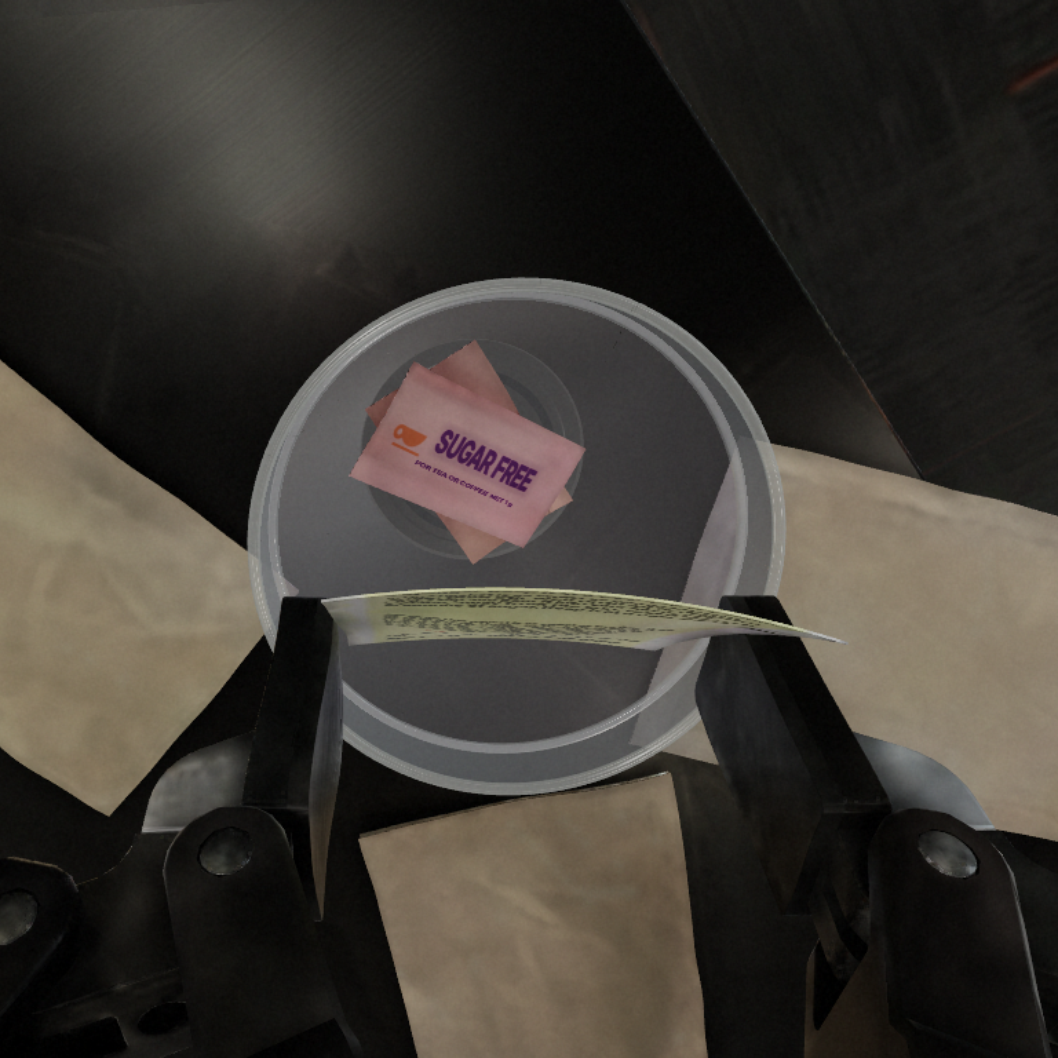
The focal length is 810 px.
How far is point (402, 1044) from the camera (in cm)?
30.6
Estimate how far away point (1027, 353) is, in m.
1.218
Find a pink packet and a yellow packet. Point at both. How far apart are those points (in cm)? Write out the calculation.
Pink packet: at (499, 491), depth ≈ 23.3 cm
Yellow packet: at (601, 626), depth ≈ 10.7 cm
Difference in the image plane ≈ 2.4 cm
Depth difference = 23.3 - 10.7 = 12.6 cm
Straight-line distance = √(difference in the image plane² + depth difference²) = √(2.4² + 12.6²) = 12.8 cm
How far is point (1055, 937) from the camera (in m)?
0.078
